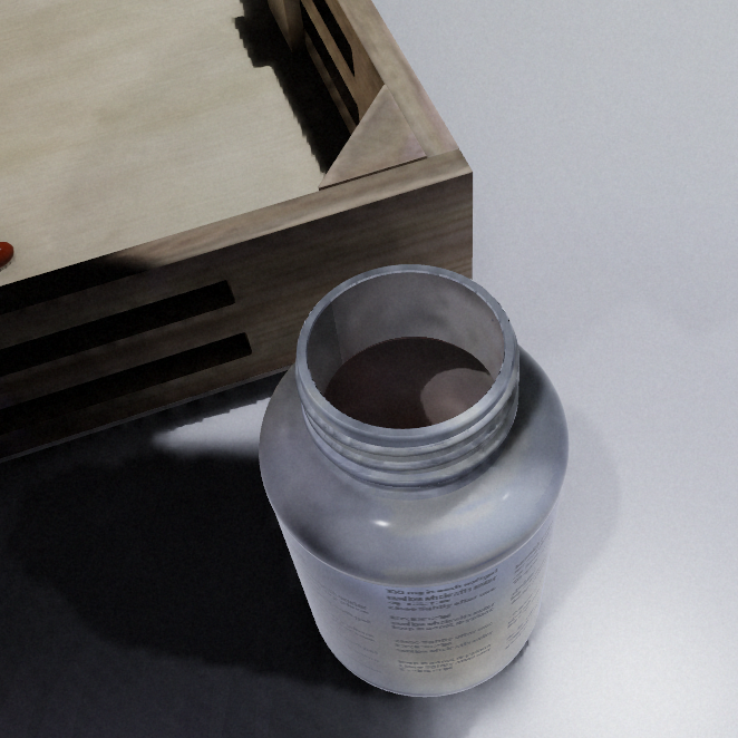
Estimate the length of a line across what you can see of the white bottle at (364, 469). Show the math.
Actual span ≈ 5.3 cm
Opposite edges: (258, 449), (558, 508)
Span in the image = √((558 - 258)² + (508 - 449)²) = 306 px
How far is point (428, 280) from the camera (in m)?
0.159
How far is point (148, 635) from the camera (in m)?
0.231
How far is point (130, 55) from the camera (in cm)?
33.6
